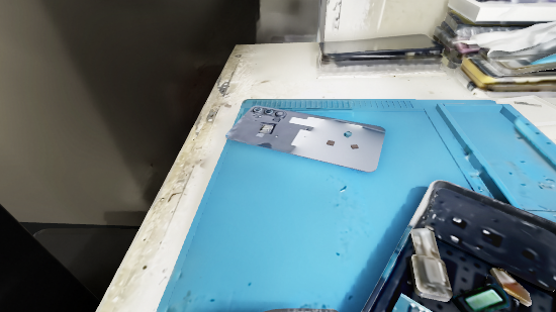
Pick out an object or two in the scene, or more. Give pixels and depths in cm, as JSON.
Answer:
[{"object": "grey phone back cover", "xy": [256, 127], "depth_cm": 29.1}]

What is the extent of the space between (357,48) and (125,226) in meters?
1.123

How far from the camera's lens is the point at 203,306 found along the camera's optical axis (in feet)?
0.520

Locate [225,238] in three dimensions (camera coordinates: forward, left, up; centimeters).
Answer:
(19.2, 3.7, -5.8)

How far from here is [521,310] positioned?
144mm

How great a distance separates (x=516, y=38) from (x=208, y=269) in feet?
1.285

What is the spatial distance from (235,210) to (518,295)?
6.68 inches

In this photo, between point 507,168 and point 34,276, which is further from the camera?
point 34,276

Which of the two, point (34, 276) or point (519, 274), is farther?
point (34, 276)

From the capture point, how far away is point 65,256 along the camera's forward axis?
2.347 ft

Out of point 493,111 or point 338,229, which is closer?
point 338,229

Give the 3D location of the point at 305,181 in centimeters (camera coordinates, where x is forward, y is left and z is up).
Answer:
(23.2, -2.3, -2.1)

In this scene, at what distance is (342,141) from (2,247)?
520mm

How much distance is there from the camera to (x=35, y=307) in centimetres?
45.2

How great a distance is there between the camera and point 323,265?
0.176 meters

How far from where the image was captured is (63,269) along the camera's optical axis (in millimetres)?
509

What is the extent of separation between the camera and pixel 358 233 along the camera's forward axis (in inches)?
7.57

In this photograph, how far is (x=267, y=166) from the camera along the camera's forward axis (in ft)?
0.816
